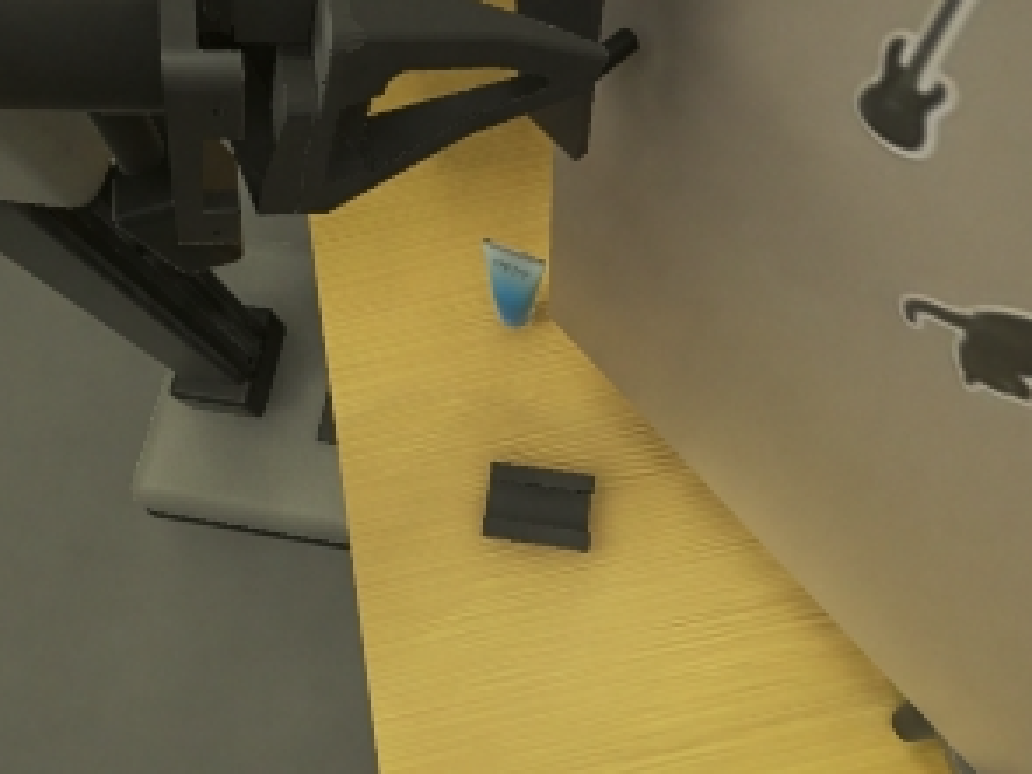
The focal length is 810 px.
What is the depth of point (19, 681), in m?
1.342
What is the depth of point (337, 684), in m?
1.297
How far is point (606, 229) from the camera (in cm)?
38.2
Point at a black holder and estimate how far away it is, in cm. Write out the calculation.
Position in the image: (536, 509)
Edges: (486, 499), (586, 513)
Span in pixels = √((586 - 486)² + (513 - 499)²) = 101 px
Physical span ≈ 8.1 cm
Distance = focal length · physical span / span in pixels = 810 · 8.1 / 101 = 65.0 cm
